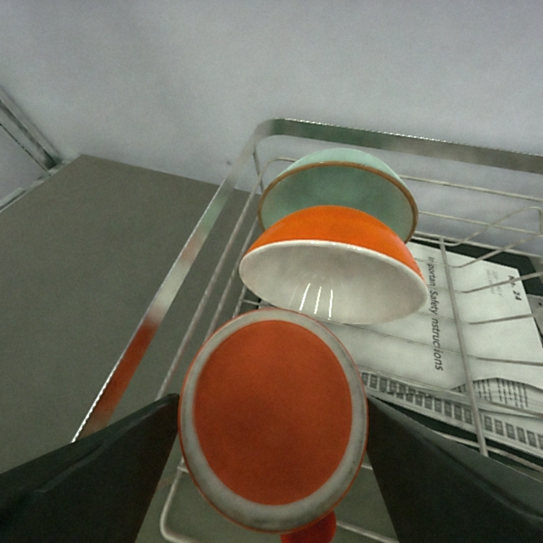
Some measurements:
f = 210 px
### Depth order question: does the orange mug seen at x=306, y=449 come after the orange bowl seen at x=368, y=260 going away from the camera?
no

### Depth order question: does the metal wire dish rack seen at x=132, y=354 come after the surface at x=468, y=432 going away from the camera?
no

### Depth order question: does the surface at x=412, y=83 come after the surface at x=69, y=310 going away from the camera?
no

### Depth order question: does the surface at x=293, y=83 come after the surface at x=389, y=274 going away from the camera?
yes

### What's the camera's distance to the surface at x=228, y=276? Tell me briefly.
Around 9.5 inches.

### What's the distance from my viewpoint to the surface at x=534, y=31? Tell me briefly.
5.4 inches or so.

